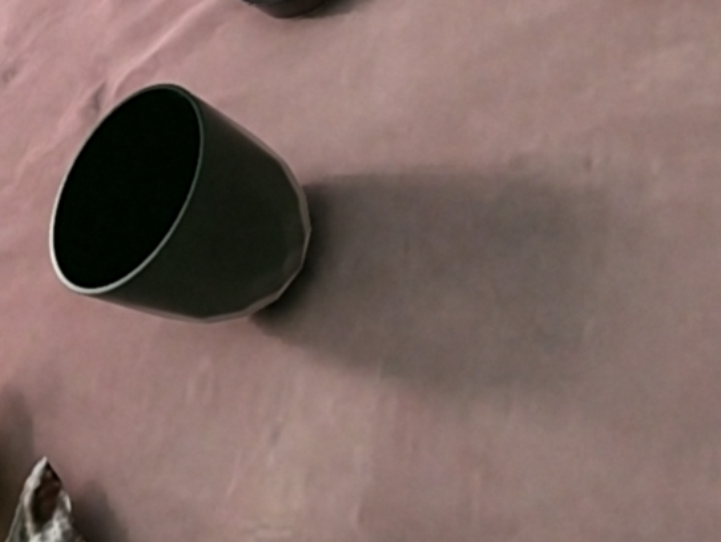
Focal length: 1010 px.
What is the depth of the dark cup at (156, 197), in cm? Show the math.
Real size ≈ 9.1 cm
Edges: (67, 171), (307, 243)
Size in the image = √((307 − 67)² + (243 − 171)²) = 251 px
Depth = focal length × real size ÷ size in the image = 1010 × 9.1 ÷ 251 = 36.6 cm
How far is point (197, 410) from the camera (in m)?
0.382
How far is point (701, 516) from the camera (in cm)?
25.9
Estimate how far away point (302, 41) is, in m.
0.435
